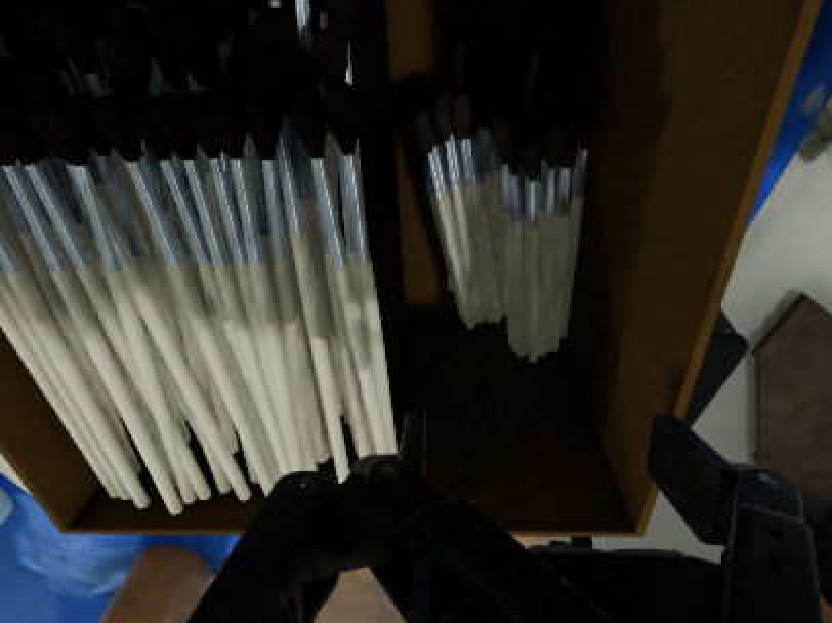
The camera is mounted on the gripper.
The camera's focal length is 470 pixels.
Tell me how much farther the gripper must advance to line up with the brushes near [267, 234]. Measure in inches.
Roughly 1.1 inches.
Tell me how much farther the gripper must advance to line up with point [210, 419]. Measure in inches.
Roughly 1.9 inches.
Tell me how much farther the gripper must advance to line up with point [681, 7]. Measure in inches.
Roughly 2.0 inches.
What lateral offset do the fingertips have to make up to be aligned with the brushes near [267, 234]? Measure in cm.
Roughly 9.9 centimetres left for the brushes near [267, 234].
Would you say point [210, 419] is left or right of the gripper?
Easy: left.
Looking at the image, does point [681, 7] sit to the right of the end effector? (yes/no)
Yes
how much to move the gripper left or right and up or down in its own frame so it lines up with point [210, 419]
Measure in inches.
The gripper should go 5.6 inches left and 0.9 inches down.
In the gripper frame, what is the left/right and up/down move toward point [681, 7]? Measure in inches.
In the gripper's own frame, pointing the fingers straight at point [681, 7] calls for a shift of 2.2 inches right and 5.8 inches up.
